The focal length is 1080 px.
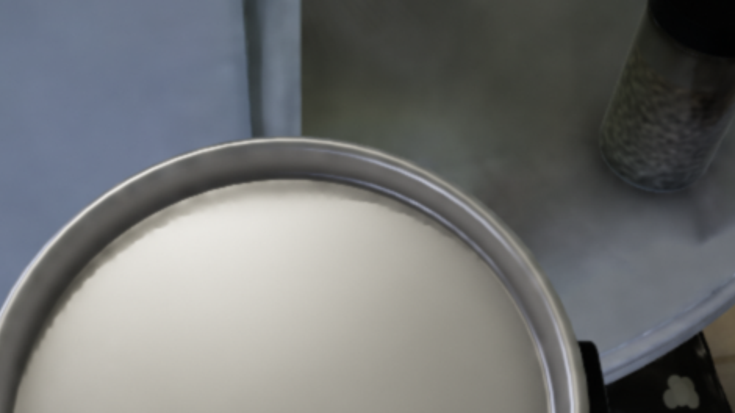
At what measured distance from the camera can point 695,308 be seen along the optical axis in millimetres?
389

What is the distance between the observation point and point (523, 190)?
16.16 inches

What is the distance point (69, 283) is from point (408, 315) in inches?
1.25

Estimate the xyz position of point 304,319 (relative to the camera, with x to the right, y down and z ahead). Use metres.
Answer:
(-0.006, 0.010, 0.099)

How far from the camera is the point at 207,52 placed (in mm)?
184

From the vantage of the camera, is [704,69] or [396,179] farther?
[704,69]

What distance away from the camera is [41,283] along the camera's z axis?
0.320 feet

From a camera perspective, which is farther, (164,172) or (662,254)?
(662,254)

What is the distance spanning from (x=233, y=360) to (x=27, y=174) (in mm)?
124

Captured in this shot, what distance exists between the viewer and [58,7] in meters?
0.17

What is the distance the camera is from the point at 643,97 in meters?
0.38

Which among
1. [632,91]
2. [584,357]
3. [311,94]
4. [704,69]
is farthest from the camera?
[311,94]

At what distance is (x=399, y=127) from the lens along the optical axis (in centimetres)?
42.3

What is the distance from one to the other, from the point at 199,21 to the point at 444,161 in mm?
246

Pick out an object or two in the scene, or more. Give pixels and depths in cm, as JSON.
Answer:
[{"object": "small container", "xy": [671, 133], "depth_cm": 38.0}]

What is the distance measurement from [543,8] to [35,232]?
0.952 feet

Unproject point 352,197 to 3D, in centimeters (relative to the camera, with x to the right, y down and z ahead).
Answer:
(-0.1, -0.1, 10.6)

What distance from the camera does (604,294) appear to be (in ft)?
1.27
